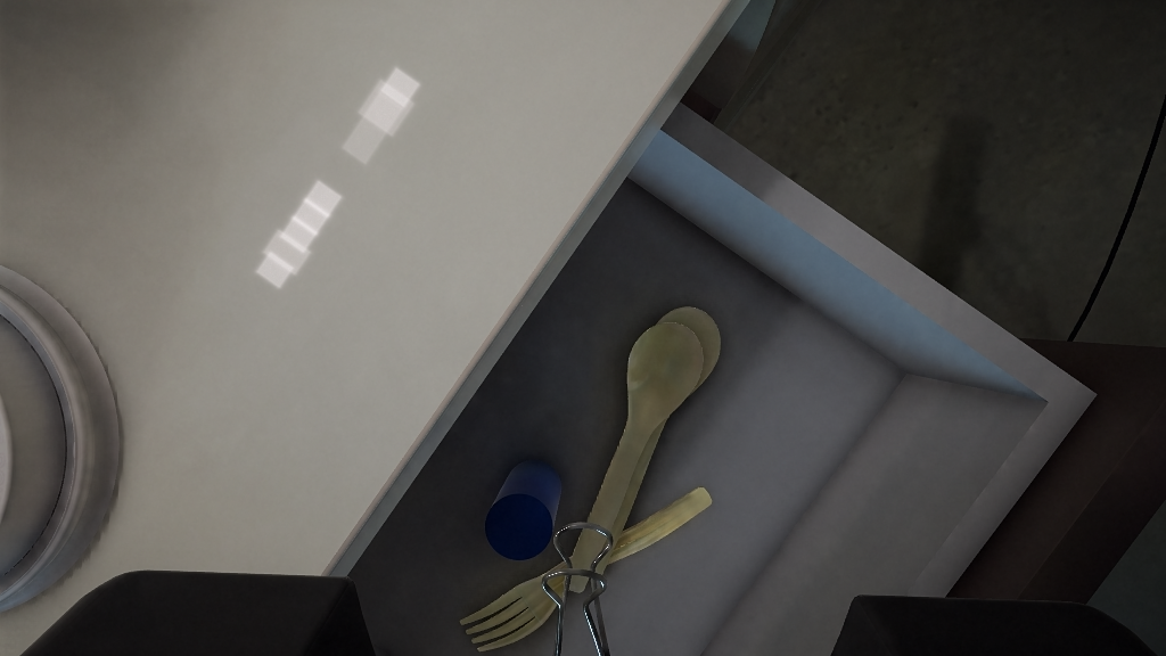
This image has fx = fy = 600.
Operator: need width of the blue cylinder near (524,510)
(A) 2.8 centimetres
(B) 5.8 centimetres
Robot: (A)
